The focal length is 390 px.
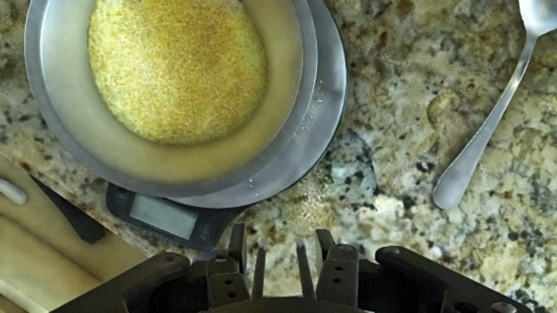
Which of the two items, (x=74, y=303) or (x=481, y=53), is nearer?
(x=74, y=303)

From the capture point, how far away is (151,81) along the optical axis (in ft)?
0.692

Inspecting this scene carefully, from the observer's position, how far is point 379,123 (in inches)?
10.84

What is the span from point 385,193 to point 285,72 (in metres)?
0.128

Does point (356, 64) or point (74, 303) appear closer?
point (74, 303)

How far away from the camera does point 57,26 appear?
0.607 feet

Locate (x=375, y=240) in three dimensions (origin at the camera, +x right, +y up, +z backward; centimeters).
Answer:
(7.1, -6.2, -28.4)

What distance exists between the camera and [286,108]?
194 mm

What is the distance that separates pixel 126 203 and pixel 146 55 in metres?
0.112

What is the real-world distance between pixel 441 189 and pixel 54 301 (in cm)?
37.4

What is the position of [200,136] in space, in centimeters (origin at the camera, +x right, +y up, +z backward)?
(-4.5, 1.1, -22.2)

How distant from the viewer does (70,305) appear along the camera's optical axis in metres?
0.111

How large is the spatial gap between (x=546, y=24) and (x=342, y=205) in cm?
18.4

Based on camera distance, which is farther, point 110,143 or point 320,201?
point 320,201

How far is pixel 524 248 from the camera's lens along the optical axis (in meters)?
0.284

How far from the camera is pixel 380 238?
11.17 inches

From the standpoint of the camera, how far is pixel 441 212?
0.924 feet

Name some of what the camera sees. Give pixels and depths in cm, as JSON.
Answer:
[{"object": "yellow granules", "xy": [150, 76], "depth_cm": 21.0}, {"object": "silver spoon", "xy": [458, 178], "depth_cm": 27.5}, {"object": "silver bowl", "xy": [129, 160], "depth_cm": 19.7}]
